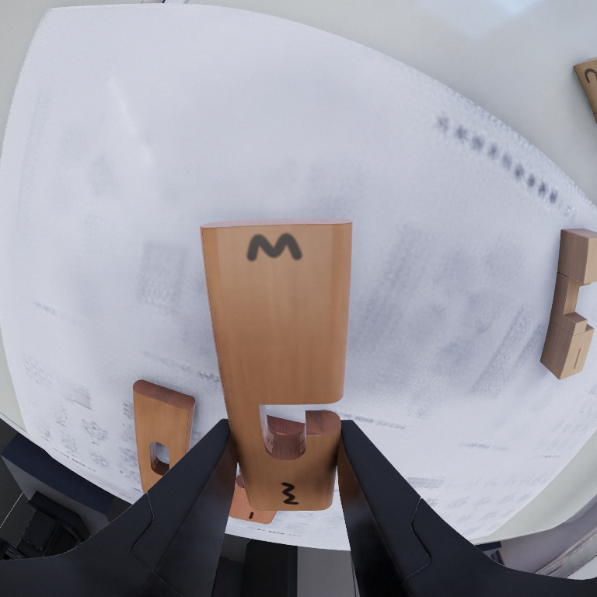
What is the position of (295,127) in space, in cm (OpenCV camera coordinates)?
(-0.1, -5.3, 8.5)

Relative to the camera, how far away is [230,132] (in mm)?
85

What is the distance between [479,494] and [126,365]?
240 millimetres

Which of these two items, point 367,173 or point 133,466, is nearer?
point 367,173

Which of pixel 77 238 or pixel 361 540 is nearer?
pixel 361 540

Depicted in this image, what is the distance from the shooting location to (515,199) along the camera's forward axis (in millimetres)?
90

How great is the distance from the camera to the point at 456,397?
12.3 centimetres

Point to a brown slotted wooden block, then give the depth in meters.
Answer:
(305, 274), 0.054 meters

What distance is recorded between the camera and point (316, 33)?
72 millimetres

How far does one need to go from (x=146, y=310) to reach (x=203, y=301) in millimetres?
25

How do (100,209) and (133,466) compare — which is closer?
(100,209)

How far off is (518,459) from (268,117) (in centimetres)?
23.9

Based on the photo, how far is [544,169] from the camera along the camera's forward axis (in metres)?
0.085

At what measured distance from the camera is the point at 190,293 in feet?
0.345

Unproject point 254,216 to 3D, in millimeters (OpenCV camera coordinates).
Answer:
(-14, -27, 95)

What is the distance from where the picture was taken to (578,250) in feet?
0.277

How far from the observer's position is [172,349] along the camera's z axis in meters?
0.114

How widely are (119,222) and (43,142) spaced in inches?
2.16
